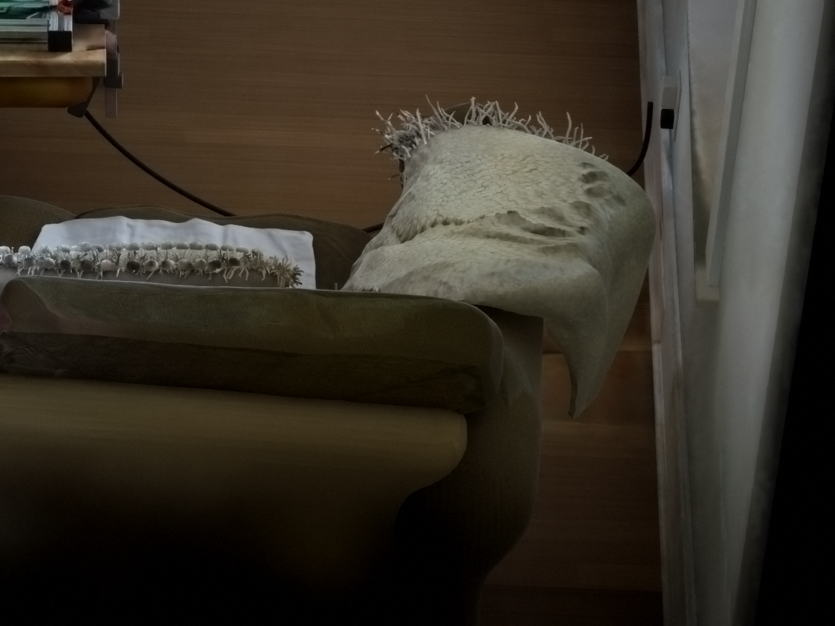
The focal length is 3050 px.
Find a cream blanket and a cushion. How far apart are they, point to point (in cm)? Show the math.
Cream blanket: pixel (493, 182), depth ~ 468.8 cm
Cushion: pixel (323, 340), depth ~ 414.1 cm
Offset in the image plane ~ 34.1 cm
Depth offset = 468.8 - 414.1 = 54.7 cm
Distance = sqrt(offset in the image plane**2 + depth offset**2) = sqrt(34.1**2 + 54.7**2) = 64.5 cm
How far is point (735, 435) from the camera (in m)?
4.385
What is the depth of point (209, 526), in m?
4.242
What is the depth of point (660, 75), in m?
6.092
